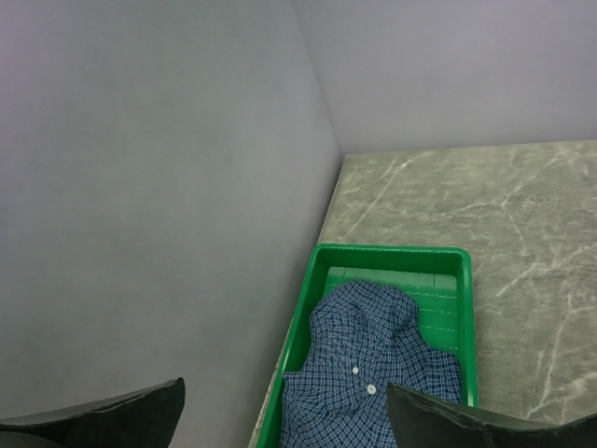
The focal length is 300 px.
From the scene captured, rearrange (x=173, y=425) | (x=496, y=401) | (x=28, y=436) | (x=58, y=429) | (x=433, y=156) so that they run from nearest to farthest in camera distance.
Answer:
1. (x=28, y=436)
2. (x=58, y=429)
3. (x=173, y=425)
4. (x=496, y=401)
5. (x=433, y=156)

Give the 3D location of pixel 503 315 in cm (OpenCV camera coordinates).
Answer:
(29.6, 13.1, 43.4)

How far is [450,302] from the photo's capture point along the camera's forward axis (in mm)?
465

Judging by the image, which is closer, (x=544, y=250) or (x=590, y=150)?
(x=544, y=250)

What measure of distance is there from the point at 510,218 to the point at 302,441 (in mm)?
478

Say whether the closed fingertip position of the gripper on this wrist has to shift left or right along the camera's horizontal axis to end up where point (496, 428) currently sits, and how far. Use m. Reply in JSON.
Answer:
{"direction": "right", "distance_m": 0.047}

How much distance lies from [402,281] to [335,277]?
0.119 m

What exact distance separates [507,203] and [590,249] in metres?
0.133

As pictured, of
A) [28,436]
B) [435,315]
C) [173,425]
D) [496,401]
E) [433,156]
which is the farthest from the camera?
[433,156]

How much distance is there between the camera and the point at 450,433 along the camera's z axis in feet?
0.258

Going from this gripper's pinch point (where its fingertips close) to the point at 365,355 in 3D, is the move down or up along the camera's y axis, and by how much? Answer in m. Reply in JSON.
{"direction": "down", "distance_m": 0.113}

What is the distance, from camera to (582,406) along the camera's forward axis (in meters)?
0.350

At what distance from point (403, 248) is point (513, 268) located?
0.555ft

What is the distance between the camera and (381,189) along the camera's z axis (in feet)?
2.162

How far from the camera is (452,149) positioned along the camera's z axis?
658 millimetres

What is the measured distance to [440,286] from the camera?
19.11 inches

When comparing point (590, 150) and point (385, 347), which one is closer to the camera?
point (385, 347)

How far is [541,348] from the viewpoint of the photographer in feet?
1.296

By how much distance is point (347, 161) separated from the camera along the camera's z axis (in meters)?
0.756

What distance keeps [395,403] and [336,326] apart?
338 mm

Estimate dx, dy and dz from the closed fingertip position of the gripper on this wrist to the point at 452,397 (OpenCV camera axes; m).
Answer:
(0.185, 0.136, 0.223)

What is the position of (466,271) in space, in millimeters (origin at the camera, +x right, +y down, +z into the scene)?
(239, 67, 425)

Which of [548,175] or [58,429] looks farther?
[548,175]

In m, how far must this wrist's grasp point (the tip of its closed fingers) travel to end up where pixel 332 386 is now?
0.315

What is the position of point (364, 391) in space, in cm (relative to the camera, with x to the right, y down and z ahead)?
(8.2, 20.8, 37.3)

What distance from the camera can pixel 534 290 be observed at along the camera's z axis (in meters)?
0.439

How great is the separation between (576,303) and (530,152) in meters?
0.311
